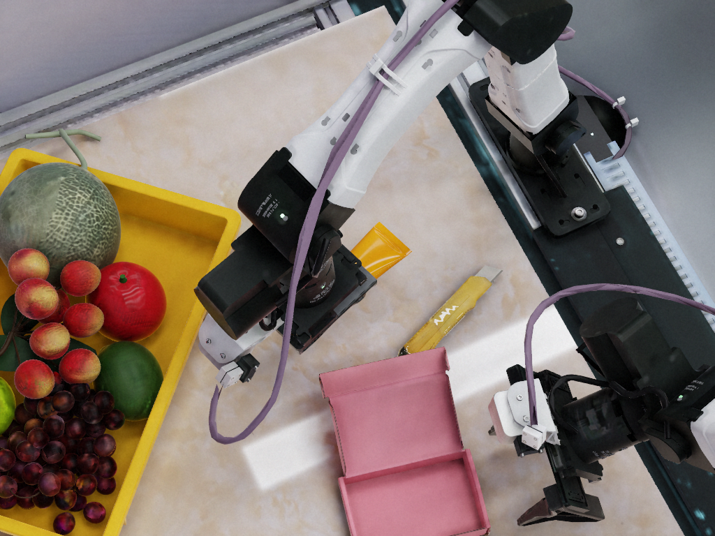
* **the dark purple grapes at <34, 460> z-depth:** 1.4 meters.
* **the yellow utility knife at <463, 298> z-depth:** 1.6 meters.
* **the spot at pixel <385, 462> z-depth:** 1.5 meters.
* **the pink box at <394, 447> z-depth:** 1.5 meters.
* **the spot at pixel <655, 83> z-depth:** 1.7 meters.
* **the spot at pixel <31, 460> z-depth:** 1.4 meters.
